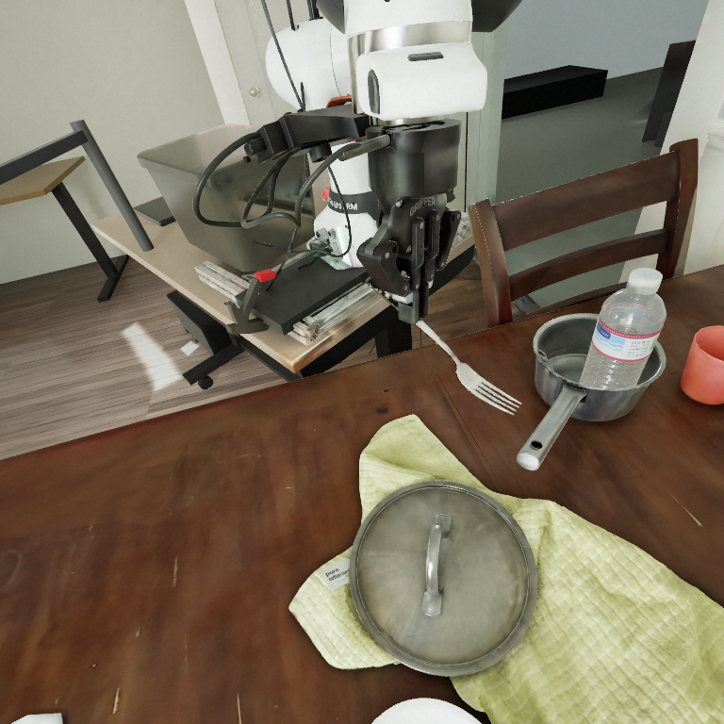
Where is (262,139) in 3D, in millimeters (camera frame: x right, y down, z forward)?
(-76, -170, 307)

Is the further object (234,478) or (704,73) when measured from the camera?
(704,73)

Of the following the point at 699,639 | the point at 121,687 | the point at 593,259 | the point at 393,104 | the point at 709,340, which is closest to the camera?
the point at 393,104

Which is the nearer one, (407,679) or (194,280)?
(407,679)

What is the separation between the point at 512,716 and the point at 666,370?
0.50 metres

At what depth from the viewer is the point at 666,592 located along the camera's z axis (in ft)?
1.18

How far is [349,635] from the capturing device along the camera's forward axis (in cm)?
38.6

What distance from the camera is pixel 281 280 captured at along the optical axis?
0.83 metres

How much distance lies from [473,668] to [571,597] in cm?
11.5

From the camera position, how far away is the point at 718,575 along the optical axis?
1.299 feet

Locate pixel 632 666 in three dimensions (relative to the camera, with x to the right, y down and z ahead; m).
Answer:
(0.225, 0.255, 0.335)

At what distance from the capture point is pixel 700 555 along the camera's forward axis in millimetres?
411

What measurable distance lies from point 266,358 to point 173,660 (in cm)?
140.0

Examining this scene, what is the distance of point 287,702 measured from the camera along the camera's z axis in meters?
0.37

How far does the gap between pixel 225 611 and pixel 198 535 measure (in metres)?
0.11

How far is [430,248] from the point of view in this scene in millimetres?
369

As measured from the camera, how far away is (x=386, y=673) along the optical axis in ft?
1.24
